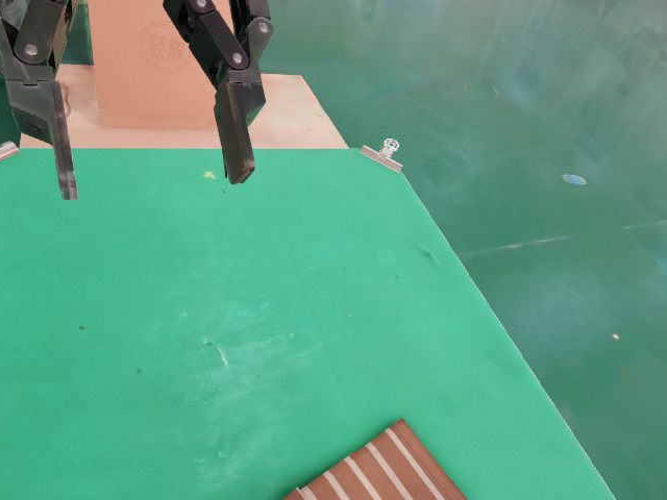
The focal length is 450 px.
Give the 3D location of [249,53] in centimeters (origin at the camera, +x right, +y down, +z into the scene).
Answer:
(-3.6, -8.4, 19.3)

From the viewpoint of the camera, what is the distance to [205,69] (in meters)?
0.20

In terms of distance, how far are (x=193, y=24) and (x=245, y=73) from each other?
0.109ft

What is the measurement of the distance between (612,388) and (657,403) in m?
0.16

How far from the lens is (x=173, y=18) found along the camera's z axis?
200 millimetres

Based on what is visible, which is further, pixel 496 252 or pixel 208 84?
pixel 496 252

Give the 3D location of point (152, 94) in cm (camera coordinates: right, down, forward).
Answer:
(-62.7, -54.0, 153.9)

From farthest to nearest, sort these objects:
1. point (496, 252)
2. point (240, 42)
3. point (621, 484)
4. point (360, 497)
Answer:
point (496, 252) > point (621, 484) > point (360, 497) > point (240, 42)

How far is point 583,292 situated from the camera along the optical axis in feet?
5.81

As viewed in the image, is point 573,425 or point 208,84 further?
point 208,84

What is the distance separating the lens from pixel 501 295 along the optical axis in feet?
5.34

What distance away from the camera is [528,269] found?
1.77 m

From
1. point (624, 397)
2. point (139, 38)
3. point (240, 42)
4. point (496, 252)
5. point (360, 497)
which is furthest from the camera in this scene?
point (496, 252)

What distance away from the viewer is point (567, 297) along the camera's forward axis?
1725 mm

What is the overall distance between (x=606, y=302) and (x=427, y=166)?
88.5 centimetres

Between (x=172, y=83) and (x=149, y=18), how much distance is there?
0.23m

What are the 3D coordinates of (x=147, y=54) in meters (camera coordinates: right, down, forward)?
(-0.600, -0.630, 1.432)

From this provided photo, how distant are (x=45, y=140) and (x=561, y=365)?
162.3 centimetres

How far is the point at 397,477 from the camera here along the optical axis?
0.41 metres

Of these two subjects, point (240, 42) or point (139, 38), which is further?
point (139, 38)

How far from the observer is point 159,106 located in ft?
5.19

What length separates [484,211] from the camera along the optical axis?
1935 mm

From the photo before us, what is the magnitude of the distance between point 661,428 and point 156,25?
6.531ft
